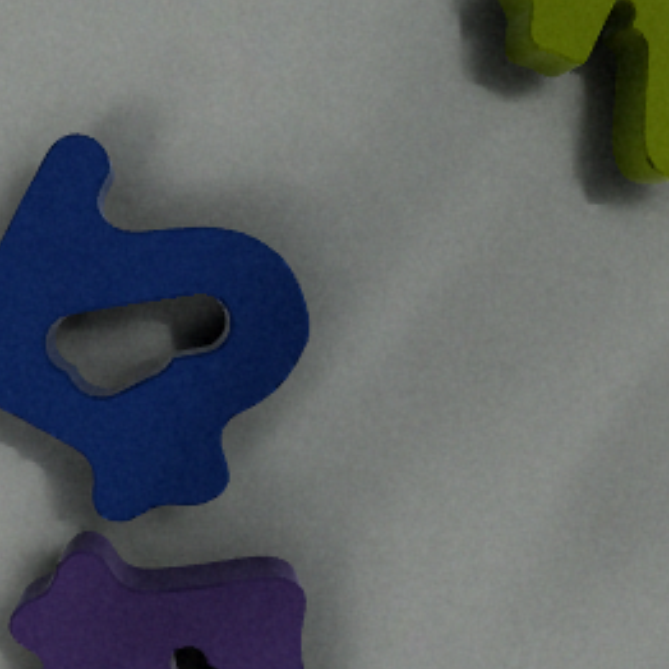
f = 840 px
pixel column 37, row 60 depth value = 9.0 cm
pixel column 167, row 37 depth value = 9.2 cm
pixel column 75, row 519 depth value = 9.4 cm
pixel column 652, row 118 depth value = 9.6 cm
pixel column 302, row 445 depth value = 9.9 cm
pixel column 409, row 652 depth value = 10.3 cm
